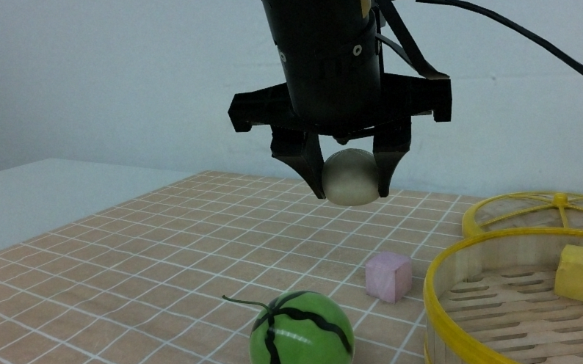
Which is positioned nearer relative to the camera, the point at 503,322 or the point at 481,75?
the point at 503,322

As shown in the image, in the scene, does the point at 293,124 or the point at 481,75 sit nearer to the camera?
the point at 293,124

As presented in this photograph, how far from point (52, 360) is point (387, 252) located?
0.32 m

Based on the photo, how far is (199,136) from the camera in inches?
39.20

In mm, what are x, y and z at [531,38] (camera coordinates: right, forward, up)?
(153, 279, 92)

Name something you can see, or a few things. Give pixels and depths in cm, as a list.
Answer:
- pale pink cube [390,266]: 43.6 cm
- green watermelon [300,362]: 29.5 cm
- bun [353,169]: 33.0 cm

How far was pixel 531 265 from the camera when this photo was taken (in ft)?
1.38

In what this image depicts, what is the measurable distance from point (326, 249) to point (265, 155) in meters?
0.38

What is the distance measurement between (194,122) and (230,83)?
5.63 inches

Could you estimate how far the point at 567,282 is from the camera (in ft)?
1.19

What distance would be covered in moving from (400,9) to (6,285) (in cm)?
64.1

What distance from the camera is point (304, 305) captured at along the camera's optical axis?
1.029 ft

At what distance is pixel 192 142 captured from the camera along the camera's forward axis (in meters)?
1.01

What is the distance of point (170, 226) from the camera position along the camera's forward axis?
699 millimetres

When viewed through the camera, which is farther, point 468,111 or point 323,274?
point 468,111

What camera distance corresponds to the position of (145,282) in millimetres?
536

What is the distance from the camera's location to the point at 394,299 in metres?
0.43

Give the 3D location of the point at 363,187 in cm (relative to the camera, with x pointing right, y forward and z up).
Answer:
(5.3, 33.0, -0.4)
